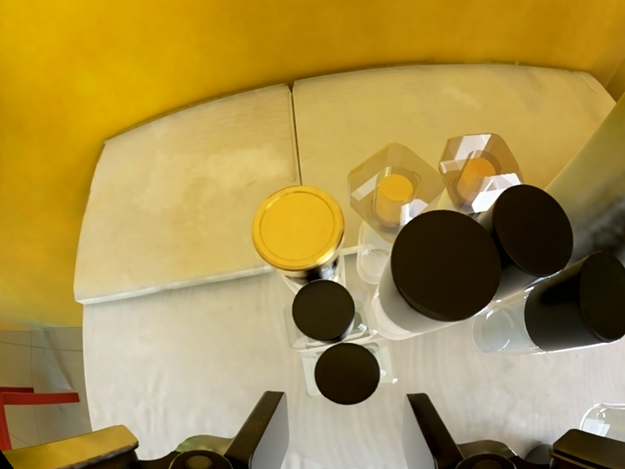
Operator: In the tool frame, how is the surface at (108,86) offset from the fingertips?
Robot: left: 20.3 centimetres, up: 18.5 centimetres and forward: 6.7 centimetres
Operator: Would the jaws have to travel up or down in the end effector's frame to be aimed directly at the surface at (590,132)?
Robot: up
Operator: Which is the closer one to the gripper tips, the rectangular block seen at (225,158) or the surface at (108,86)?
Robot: the rectangular block seen at (225,158)
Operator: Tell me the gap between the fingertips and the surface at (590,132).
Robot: 32.0 centimetres
